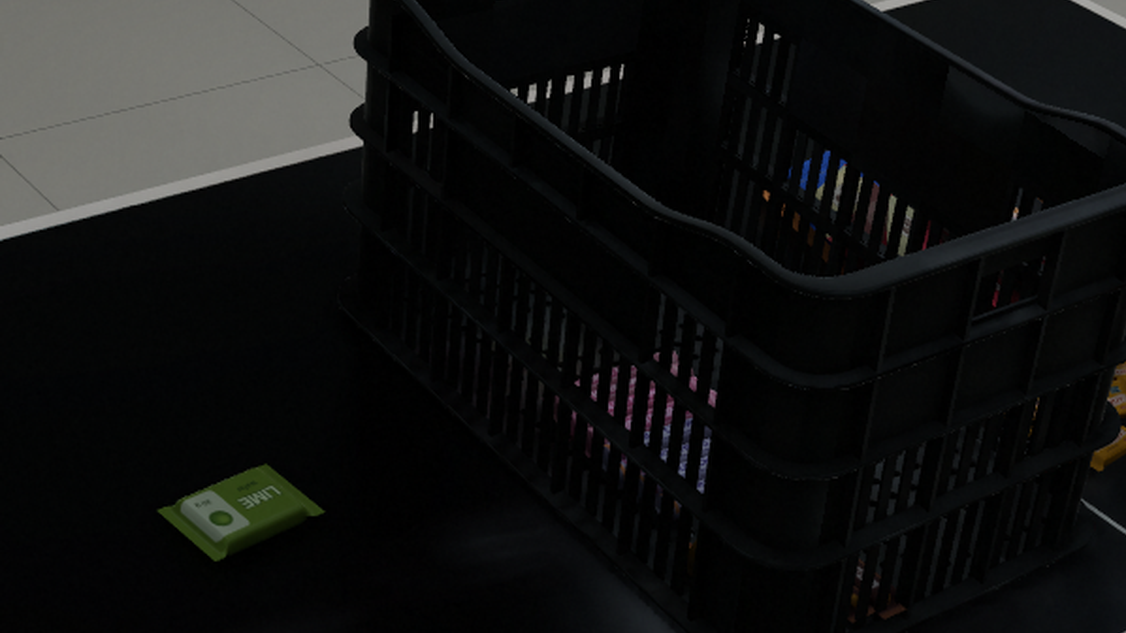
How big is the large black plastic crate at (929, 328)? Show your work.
Physical size ≈ 62.9 cm
Edges: (367, 73), (1082, 489)
Size in the image = √((1082 - 367)² + (489 - 73)²) = 827 px
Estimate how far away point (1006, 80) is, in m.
2.437
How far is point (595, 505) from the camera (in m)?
1.642
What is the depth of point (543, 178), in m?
1.588
